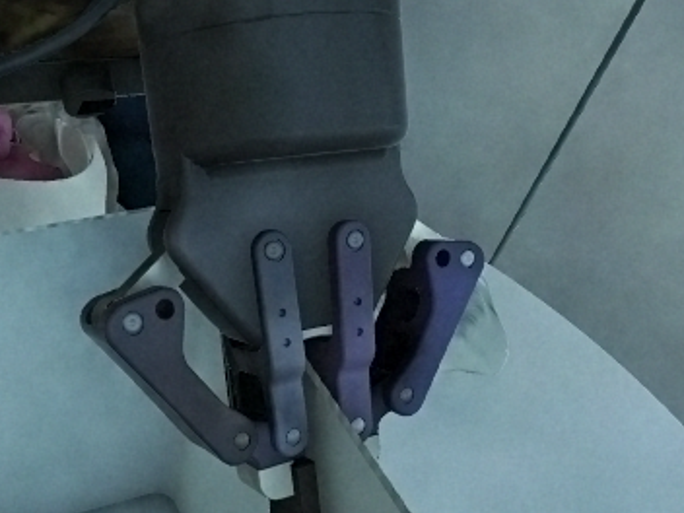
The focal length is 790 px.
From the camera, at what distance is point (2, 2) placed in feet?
0.82

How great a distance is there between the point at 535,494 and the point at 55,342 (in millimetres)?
407

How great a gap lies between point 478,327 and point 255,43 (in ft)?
1.42

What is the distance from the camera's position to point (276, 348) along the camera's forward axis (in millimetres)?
222

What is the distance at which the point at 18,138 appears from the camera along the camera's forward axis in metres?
0.56

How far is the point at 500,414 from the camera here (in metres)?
0.65

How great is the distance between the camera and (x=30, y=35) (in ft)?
0.81

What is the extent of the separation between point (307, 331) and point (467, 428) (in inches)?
16.58

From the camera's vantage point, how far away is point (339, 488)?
0.23 meters

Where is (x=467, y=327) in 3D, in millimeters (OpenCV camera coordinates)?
(87, 52, 590)

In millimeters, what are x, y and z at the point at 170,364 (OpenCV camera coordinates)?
(-46, 29, 205)

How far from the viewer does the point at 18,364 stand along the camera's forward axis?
0.29m

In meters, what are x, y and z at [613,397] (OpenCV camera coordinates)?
(0.230, 0.125, 0.732)

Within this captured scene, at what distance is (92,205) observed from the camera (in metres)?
0.50

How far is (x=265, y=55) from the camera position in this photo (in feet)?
0.65
